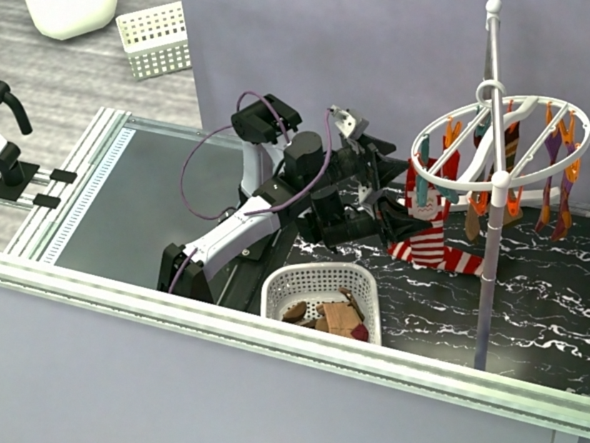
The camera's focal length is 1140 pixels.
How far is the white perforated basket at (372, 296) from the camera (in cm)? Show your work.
Real span ≈ 25.1 cm
Edge pixels: (266, 280), (379, 307)
Span in pixels = sqrt((379 - 266)^2 + (307 - 280)^2) = 116 px
Depth = focal length * real span / span in pixels = 1140 * 25.1 / 116 = 246.7 cm
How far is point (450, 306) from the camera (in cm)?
245.3
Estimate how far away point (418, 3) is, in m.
2.39
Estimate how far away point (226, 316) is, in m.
1.28
